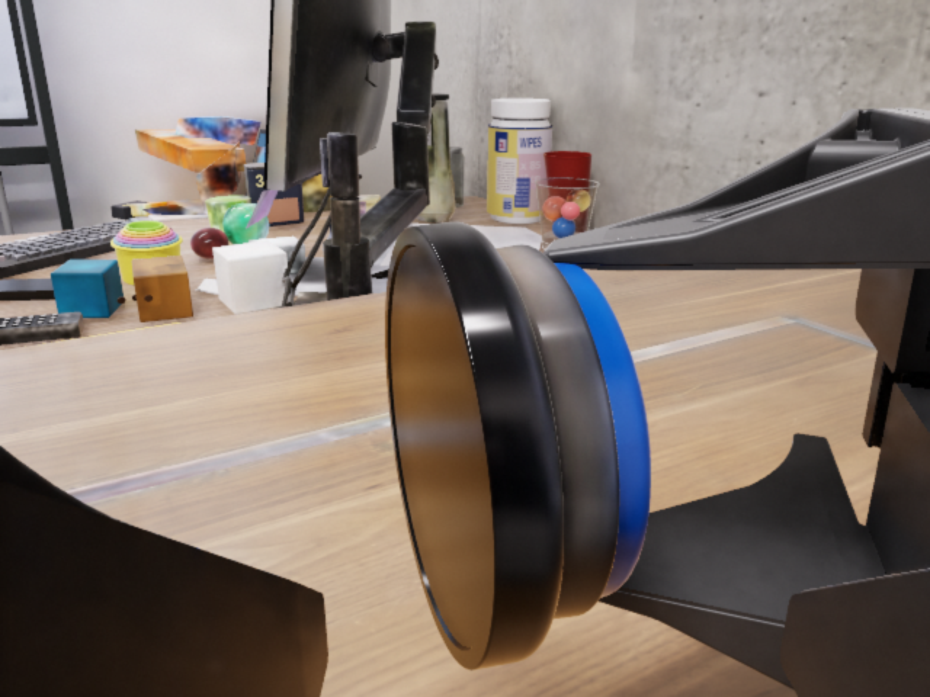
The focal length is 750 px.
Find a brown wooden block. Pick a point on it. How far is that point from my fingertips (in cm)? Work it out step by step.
Where the fingertips would meet: pixel (555, 623), depth ≈ 10.5 cm
Brown wooden block: pixel (169, 278), depth ≈ 81.4 cm
Ahead = object depth - fingertip depth = 81.4 - 10.5 = 70.9 cm
Right of the fingertips ≈ -33.3 cm
Down from the fingertips ≈ -11.5 cm
Total distance = √(ahead² + right² + down²) = √(70.9² + (-33.3)² + (-11.5)²) = 79.2 cm
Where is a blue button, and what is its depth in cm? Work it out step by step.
Position in the image: (526, 450)
Edges: (493, 245), (548, 631)
Span in the image = √((548 - 493)² + (631 - 245)²) = 390 px
True span ≈ 6.5 cm
Depth = focal length · true span / span in the image = 750 · 6.5 / 390 = 12.5 cm
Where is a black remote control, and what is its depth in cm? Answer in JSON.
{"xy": [51, 330], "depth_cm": 76.4}
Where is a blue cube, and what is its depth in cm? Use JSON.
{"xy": [102, 289], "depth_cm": 82.0}
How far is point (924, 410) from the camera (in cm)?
16.9
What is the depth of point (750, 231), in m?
0.135
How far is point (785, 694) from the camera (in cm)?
27.7
